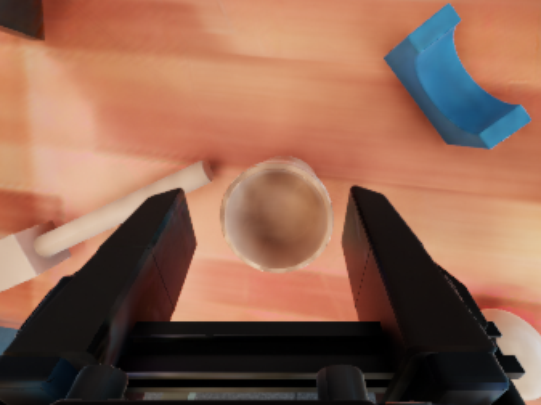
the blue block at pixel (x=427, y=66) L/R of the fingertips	Right.
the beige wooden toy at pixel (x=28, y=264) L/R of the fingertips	Left.
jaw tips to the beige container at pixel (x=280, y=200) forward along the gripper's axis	3 cm.
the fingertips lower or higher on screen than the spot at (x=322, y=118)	Lower.
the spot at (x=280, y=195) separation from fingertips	4 cm.
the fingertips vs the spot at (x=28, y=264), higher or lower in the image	Higher.
